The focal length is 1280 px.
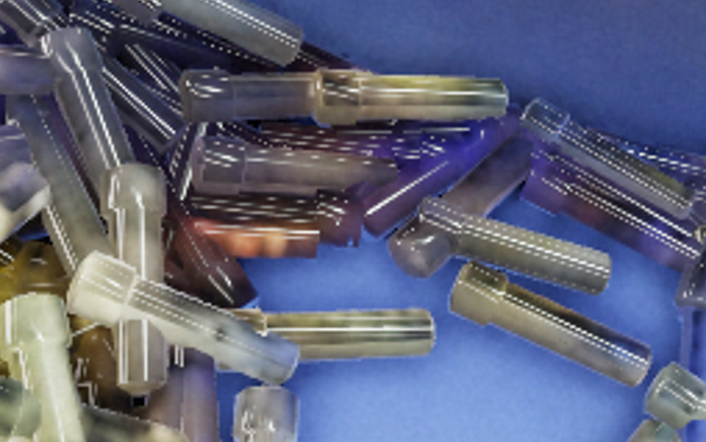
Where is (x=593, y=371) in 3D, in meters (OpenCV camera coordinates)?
(0.066, 0.042, 0.350)

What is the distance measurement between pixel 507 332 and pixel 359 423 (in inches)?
1.94

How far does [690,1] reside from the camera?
344mm

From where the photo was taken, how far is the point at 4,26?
0.34 metres

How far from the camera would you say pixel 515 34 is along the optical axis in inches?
14.43

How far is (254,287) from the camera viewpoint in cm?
33.7

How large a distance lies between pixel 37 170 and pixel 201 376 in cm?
6.4

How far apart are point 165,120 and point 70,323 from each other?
6.2cm

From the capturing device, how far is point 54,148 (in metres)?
0.33

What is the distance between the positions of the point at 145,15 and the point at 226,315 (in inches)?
3.52

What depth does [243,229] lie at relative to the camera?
34.3cm

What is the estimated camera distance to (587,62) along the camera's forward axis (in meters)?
0.37

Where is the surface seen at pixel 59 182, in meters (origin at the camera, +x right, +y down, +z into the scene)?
(-0.073, -0.010, 0.329)

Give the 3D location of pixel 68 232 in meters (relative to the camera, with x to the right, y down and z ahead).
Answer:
(-0.069, 0.003, 0.323)

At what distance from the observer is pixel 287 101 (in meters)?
0.36

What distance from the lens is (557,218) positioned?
37.9 centimetres
